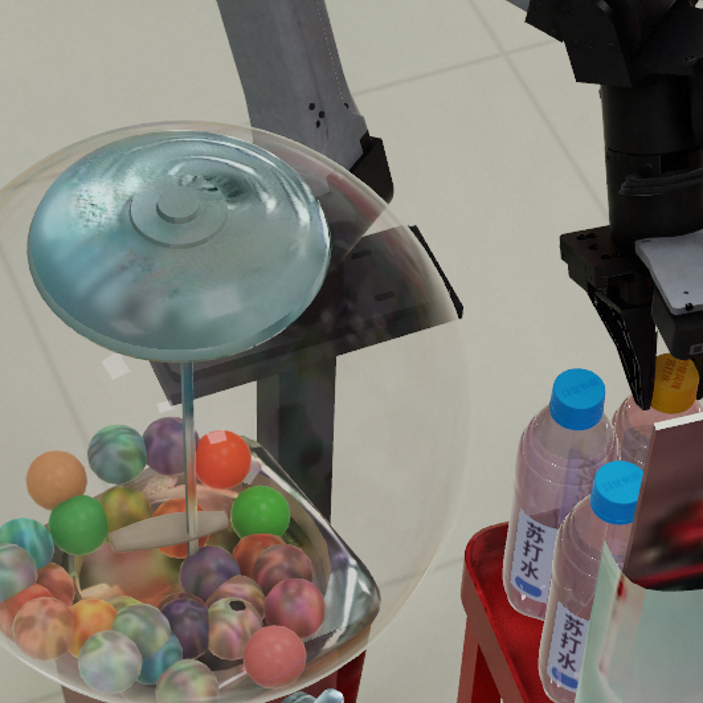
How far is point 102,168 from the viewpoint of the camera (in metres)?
1.175

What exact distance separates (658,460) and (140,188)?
269 mm

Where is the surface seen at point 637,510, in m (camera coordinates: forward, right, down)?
(1.230, 0.137, 0.076)

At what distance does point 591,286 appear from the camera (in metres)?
1.429

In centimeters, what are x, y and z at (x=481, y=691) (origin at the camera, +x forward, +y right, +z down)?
(170.8, 8.6, 22.6)

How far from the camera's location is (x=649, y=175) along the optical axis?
1406mm

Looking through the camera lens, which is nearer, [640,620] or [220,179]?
[220,179]

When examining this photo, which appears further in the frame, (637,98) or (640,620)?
(637,98)

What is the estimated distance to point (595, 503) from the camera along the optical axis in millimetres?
1422

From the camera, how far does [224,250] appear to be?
3.740 feet

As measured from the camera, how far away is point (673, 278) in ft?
4.514

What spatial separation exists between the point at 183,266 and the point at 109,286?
3.3cm

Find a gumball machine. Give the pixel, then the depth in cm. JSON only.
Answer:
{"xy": [204, 446], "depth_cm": 113.6}

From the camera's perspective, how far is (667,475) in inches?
47.64

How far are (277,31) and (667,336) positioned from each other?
12.36 inches

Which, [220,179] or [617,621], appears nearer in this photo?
[220,179]

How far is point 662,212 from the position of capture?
1.413 meters

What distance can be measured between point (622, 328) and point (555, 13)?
0.605ft
